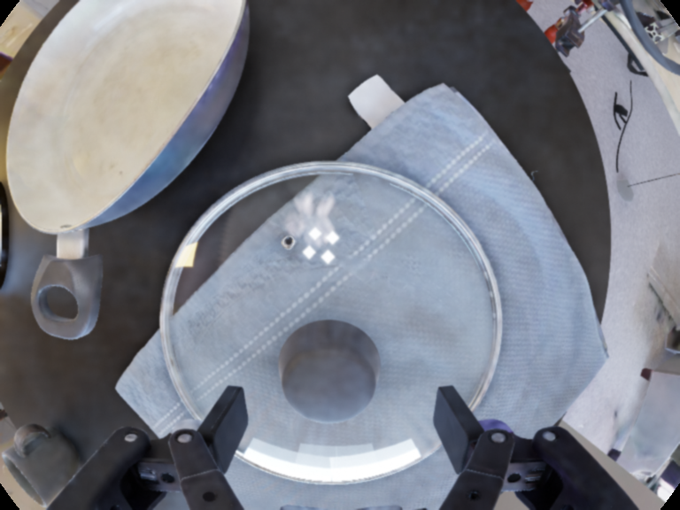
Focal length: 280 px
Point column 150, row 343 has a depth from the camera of 7.4 inches.
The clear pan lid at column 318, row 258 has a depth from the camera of 6.7 inches.
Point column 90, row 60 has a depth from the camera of 6.7 inches.
